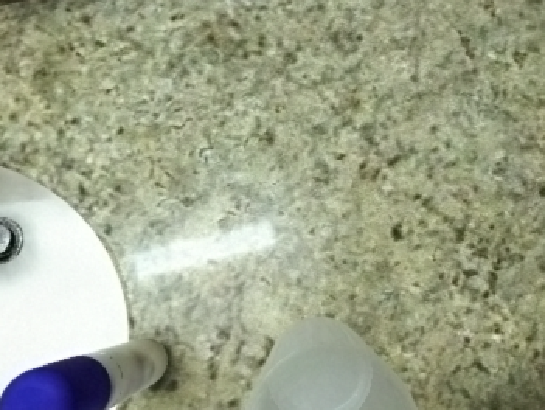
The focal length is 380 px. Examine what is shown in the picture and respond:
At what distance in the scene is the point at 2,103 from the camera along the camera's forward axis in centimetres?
35.7

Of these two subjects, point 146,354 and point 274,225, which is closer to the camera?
point 146,354

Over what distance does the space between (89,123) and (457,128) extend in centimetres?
30.6

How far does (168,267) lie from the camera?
1.014ft

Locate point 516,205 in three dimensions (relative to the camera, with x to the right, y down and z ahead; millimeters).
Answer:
(198, 1, 287)

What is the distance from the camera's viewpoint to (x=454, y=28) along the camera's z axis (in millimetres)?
326

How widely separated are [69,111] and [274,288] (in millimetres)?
228

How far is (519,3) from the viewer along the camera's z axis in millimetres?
324

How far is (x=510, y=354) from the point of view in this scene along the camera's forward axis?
0.263 meters

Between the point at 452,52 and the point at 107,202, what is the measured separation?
31.4 centimetres

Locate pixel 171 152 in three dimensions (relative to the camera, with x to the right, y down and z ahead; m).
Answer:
(-0.080, -0.041, 0.330)

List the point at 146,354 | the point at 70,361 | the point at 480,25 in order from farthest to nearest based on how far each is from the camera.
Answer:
the point at 480,25
the point at 146,354
the point at 70,361

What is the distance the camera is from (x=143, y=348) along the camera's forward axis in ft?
0.877

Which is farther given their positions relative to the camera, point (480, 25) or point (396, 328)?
point (480, 25)

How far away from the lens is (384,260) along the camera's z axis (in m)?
0.290

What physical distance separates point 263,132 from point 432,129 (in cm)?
14.1

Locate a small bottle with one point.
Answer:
(128, 370)

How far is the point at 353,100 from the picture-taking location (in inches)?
12.69
